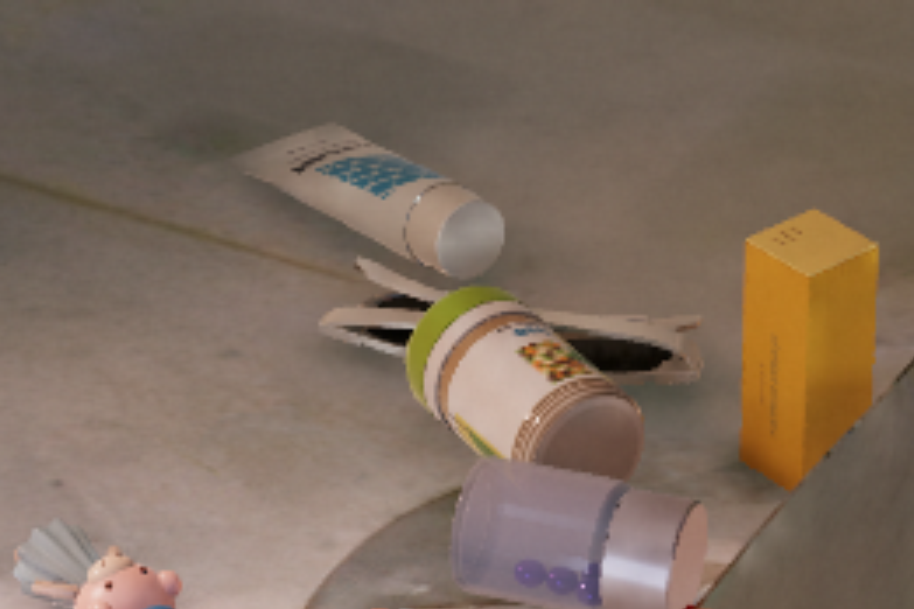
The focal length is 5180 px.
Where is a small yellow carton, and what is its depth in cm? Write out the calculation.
Pixel: (828, 267)
Opposite edges: (742, 349), (875, 354)
Size in pixels = √((875 − 742)² + (354 − 349)²) = 133 px
Real size ≈ 4.0 cm
Distance from the camera = focal length × real size ÷ size in pixels = 5180 × 4.0 ÷ 133 = 155.8 cm
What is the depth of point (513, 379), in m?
1.555
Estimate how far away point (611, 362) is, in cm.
162.8
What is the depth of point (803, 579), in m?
1.406
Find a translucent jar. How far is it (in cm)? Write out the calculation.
Pixel: (548, 519)
Opposite edges: (451, 518), (605, 548)
Size in pixels = √((605 − 451)² + (548 − 518)²) = 157 px
Real size ≈ 4.7 cm
Distance from the camera = focal length × real size ÷ size in pixels = 5180 × 4.7 ÷ 157 = 155.1 cm
